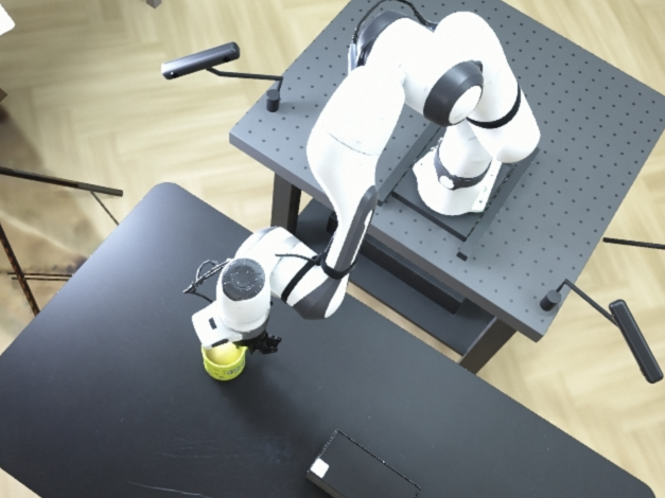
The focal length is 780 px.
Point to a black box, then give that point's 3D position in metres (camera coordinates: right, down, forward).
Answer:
(345, 480), at (0.024, 0.444, 1.497)

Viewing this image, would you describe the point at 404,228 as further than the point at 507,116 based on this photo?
Yes

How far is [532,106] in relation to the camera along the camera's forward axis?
1975mm

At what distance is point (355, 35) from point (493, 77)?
0.807 feet

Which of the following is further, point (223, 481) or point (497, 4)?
point (497, 4)

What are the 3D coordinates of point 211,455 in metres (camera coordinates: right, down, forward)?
(-0.241, 0.411, 1.561)

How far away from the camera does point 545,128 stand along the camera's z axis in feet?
6.397

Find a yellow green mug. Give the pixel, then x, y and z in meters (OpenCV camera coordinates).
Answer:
(222, 374), at (-0.223, 0.255, 1.589)

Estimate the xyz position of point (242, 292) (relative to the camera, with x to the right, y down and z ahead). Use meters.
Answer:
(-0.141, 0.069, 1.224)

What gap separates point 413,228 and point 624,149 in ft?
1.975

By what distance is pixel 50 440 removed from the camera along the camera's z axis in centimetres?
154.2

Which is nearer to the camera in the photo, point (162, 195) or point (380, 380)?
point (380, 380)

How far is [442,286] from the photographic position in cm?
232.1

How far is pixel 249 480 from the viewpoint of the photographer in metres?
1.548

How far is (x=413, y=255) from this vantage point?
70.07 inches

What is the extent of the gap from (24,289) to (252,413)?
1090 mm

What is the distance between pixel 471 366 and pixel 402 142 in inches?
30.24

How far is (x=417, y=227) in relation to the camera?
179.1 centimetres

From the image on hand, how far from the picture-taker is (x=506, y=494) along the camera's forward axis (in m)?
1.588
